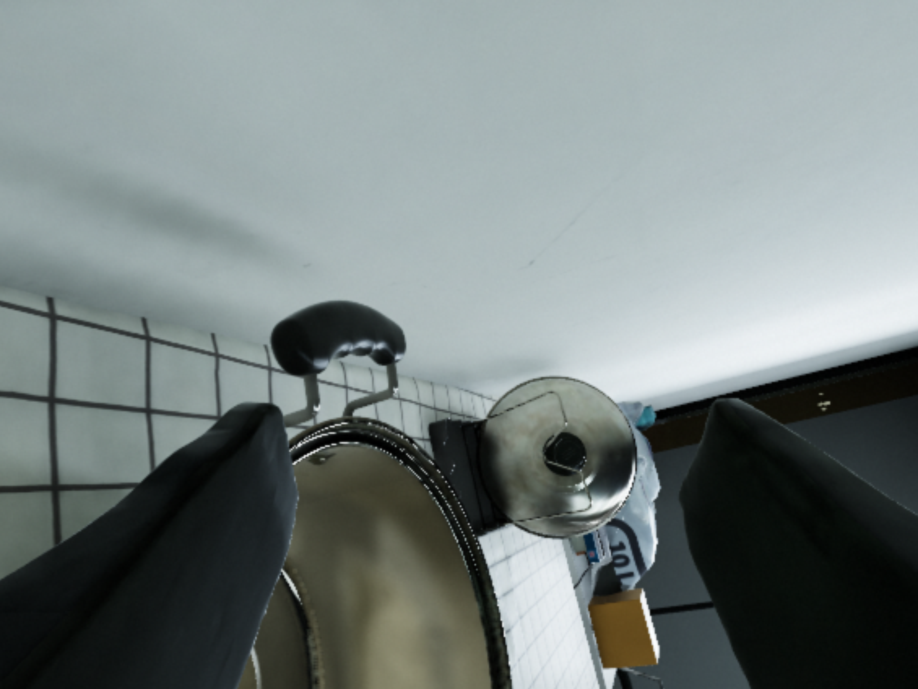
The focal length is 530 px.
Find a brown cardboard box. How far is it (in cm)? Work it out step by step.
Pixel: (623, 629)
Endpoints: (594, 638), (651, 624)
Size in pixels = sqrt((651 - 594)**2 + (638 - 624)**2) = 59 px
Real size ~ 11.6 cm
Depth = focal length * real size / size in pixels = 530 * 11.6 / 59 = 104.2 cm
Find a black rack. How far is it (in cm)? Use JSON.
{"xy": [462, 462], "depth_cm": 66.4}
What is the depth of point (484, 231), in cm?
28.3
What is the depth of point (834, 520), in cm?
5.5
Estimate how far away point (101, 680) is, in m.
0.044
